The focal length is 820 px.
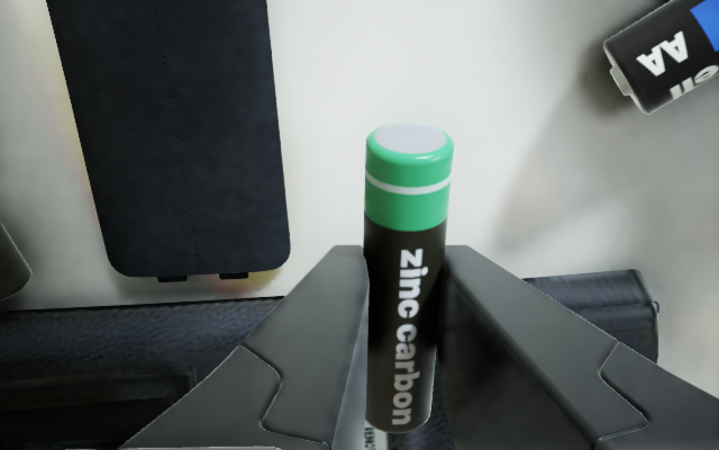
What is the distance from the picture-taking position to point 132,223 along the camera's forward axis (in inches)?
5.96

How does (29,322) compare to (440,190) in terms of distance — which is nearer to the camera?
(440,190)

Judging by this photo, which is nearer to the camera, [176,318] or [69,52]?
[69,52]

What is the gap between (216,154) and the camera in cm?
14.4

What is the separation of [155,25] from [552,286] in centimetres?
8.7

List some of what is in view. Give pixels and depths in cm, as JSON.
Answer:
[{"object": "matte black battery cover", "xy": [181, 81], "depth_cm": 13.7}]

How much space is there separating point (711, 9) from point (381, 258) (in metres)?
0.068

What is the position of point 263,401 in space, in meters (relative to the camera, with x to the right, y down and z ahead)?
(-0.008, 0.014, 0.066)

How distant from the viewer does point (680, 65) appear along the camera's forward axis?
12.7 cm

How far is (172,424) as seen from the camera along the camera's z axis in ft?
0.203

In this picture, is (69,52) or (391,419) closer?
(391,419)

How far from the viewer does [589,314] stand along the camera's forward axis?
0.153 metres

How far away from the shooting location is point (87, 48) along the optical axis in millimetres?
134

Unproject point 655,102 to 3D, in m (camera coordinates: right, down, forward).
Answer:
(0.047, -0.019, 0.131)

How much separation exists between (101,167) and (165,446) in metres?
0.096

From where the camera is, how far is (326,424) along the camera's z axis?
62mm

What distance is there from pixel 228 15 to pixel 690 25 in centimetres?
7.2

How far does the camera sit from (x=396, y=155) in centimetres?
9.2
